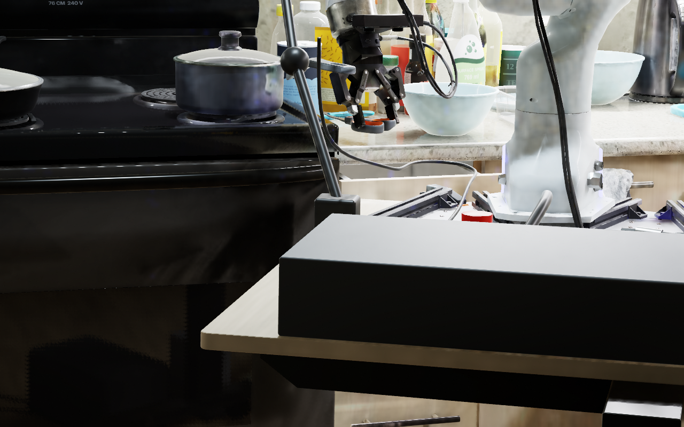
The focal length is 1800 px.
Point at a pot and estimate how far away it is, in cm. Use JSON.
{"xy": [247, 91], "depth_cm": 303.2}
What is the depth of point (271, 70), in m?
3.055
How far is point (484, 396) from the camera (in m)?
2.026
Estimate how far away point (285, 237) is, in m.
3.010
